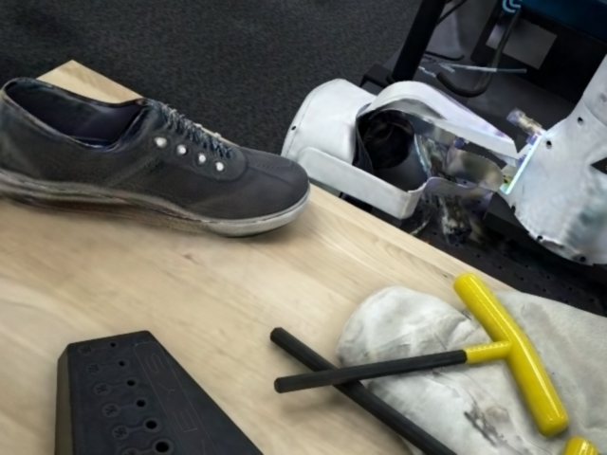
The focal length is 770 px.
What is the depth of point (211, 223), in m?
0.554
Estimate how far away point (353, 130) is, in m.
0.797
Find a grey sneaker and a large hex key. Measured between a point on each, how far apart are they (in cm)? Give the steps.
Grey sneaker: at (141, 165), depth ~ 52.1 cm
Large hex key: at (503, 326), depth ~ 52.6 cm
Difference across the image ~ 27.1 cm
Depth difference = 52.6 - 52.1 = 0.5 cm
Straight-line distance = sqrt(difference across the image**2 + depth difference**2) = sqrt(27.1**2 + 0.5**2) = 27.1 cm
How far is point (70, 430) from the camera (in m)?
0.387
